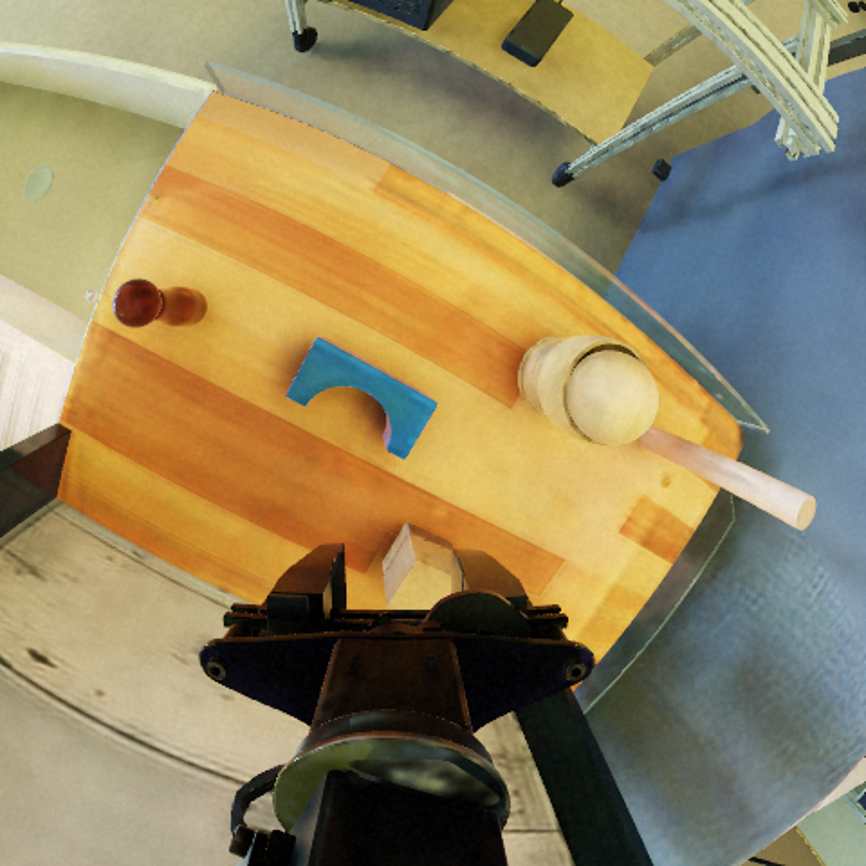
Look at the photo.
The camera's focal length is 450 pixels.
Question: Looking down the gripper's axis, how far ahead of the tips is the blue arch? Use m. Format: JSON
Answer: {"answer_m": 0.030}

Question: Given the gripper's current pointing direction, how far ahead of the fingertips is the small block? Use m. Format: JSON
Answer: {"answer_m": 0.067}

Question: left/right distance from the fingertips to the wooden egg cup
Use m. Format: JSON Count left as positive.
Answer: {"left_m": -0.064}

Question: Give me the in-plane correction for aiming the gripper at pixel (211, 184). Use m. Format: JSON Positive means left and down.
Answer: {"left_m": 0.093, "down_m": -0.179}

Question: Tool tip moves 0.04 m along its heading. Still short of the wooden egg cup afterwards? Format: JSON
Answer: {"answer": false}

Question: I want to touch pixel (396, 444). How should I move, in my own frame? Use m. Format: JSON Positive means left and down and forward.
Answer: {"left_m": 0.002, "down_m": -0.048, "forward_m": 0.038}

Question: Work out how far left or right the small block is from the claw. Use m. Format: JSON Positive means left.
Answer: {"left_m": -0.004}

